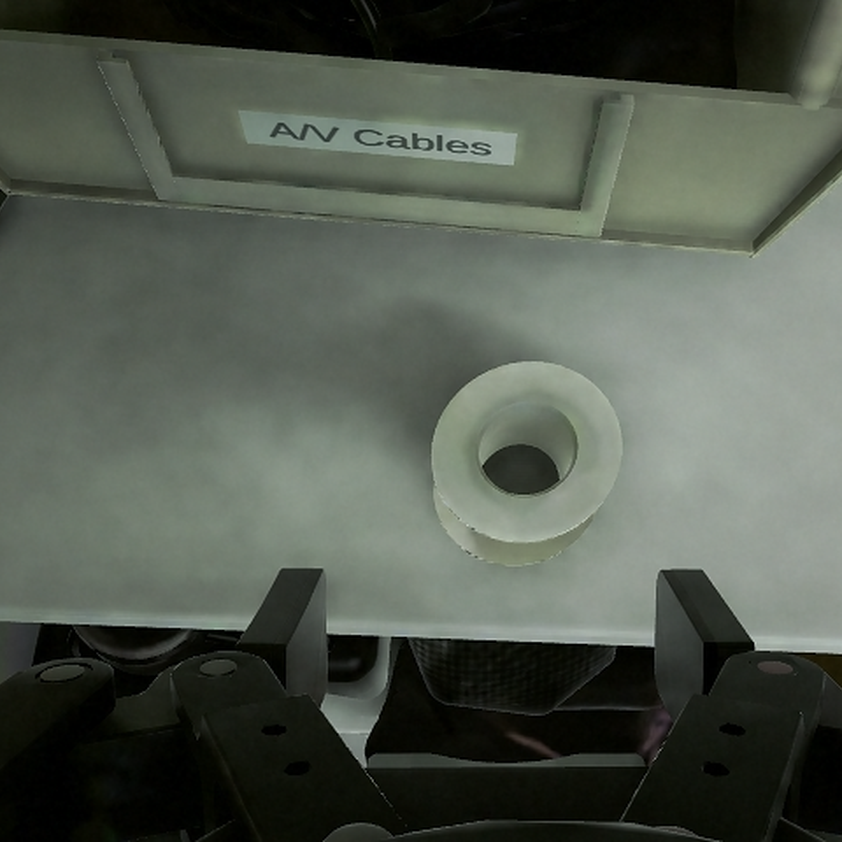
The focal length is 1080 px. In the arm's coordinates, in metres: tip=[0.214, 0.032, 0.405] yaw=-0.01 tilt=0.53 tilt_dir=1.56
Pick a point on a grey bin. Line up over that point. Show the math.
Grey bin: at (264, 155)
Spot straight below the gripper: (473, 733)
Offset right in the image ≈ -0.049 m
Offset up in the image ≈ 0.106 m
Image right, in the arm's axes = (cos(yaw), sin(yaw)) = (cos(-0.01), sin(-0.01)) = (1.000, -0.010)
Image up, in the arm's axes = (-sin(yaw), cos(yaw)) = (0.010, 1.000)
Move = offset right × image right + offset up × image up = -0.049 × (1.000, -0.010) + 0.106 × (0.010, 1.000) = (-0.048, 0.106) m
Goal = tip + move = (0.214, 0.032) + (-0.048, 0.106) = (0.166, 0.138) m
Length of the move = √((-0.048)² + 0.106²) = 0.116 m
Already lined up (within 0.02 m)? 0.116 ≥ 0.02, so no
